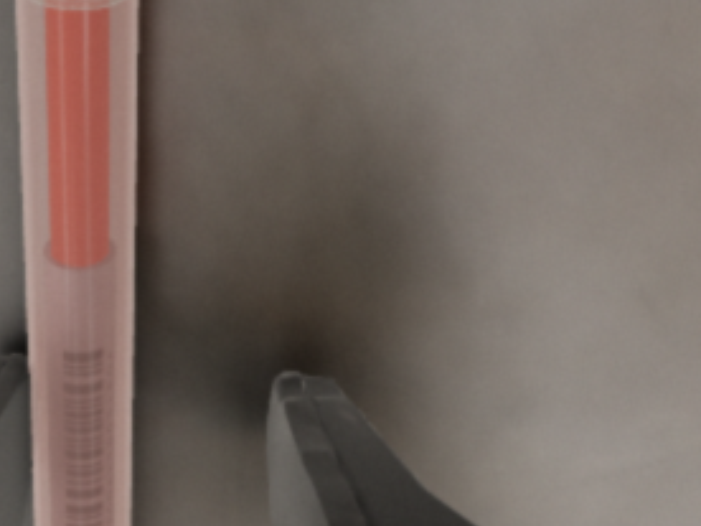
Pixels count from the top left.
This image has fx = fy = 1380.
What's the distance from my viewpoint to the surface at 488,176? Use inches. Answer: 5.5 in
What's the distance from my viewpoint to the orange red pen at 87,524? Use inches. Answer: 5.8 in
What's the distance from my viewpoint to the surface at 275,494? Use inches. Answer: 5.6 in
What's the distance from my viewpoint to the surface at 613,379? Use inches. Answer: 6.2 in
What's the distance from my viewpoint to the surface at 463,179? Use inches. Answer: 5.5 in
